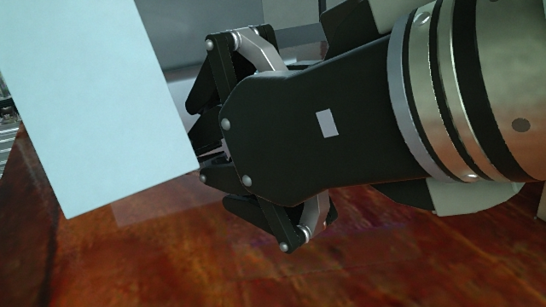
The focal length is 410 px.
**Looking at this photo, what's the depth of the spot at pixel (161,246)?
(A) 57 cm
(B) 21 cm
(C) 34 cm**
(C) 34 cm

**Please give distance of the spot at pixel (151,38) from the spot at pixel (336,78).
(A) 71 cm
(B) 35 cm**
(A) 71 cm

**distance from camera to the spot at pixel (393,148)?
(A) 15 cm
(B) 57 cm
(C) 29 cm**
(A) 15 cm

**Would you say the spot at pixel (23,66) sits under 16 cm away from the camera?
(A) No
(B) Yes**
(A) No

